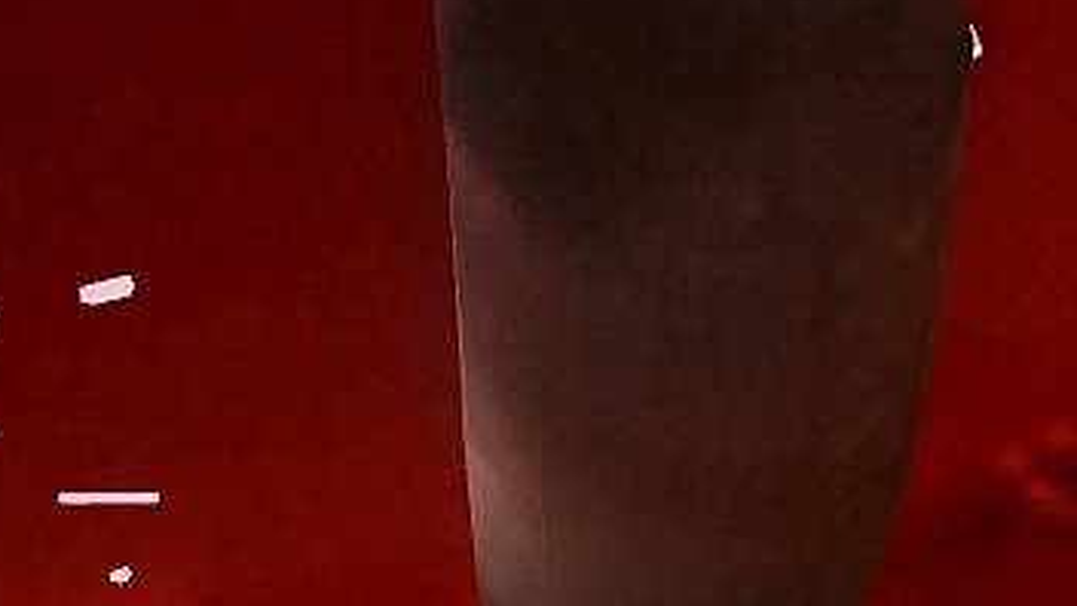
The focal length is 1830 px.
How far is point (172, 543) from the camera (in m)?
0.164
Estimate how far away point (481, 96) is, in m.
0.068
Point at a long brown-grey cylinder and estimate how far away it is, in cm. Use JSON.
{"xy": [653, 442], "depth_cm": 8.0}
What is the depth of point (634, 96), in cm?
6.6
